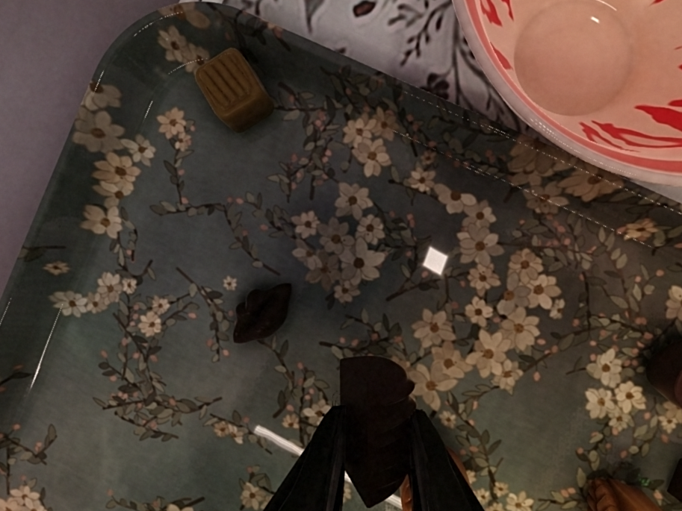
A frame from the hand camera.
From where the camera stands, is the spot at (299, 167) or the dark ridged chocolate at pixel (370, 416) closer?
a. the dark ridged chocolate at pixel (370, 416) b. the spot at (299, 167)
a. the dark ridged chocolate at pixel (370, 416)

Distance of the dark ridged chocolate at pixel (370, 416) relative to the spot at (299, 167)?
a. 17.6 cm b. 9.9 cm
b. 9.9 cm

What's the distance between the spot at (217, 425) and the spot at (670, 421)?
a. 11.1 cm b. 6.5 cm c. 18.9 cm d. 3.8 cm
c. 18.9 cm

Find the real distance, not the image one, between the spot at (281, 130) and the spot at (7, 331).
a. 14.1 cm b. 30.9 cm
a. 14.1 cm

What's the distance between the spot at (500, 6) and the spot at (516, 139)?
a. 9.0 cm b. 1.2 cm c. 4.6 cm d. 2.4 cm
c. 4.6 cm

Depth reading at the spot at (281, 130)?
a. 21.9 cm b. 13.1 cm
b. 13.1 cm

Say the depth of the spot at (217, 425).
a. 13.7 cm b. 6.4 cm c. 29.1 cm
a. 13.7 cm

